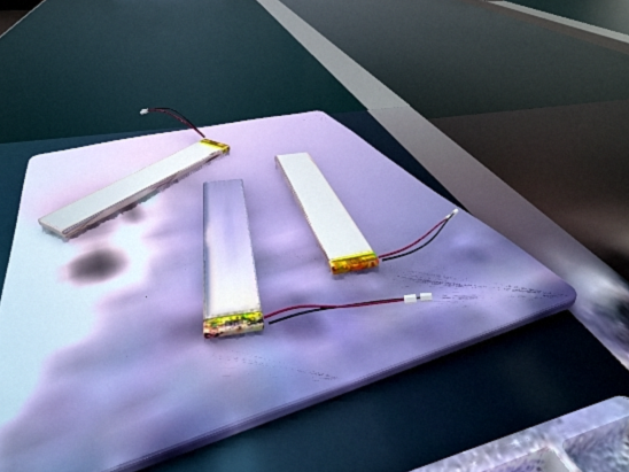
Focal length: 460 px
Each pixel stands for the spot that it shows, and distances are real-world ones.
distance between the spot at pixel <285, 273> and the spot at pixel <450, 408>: 3.7 inches
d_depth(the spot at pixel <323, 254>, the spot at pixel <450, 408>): 2.4 inches
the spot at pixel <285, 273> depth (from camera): 8.7 inches
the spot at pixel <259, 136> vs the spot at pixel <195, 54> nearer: the spot at pixel <259, 136>
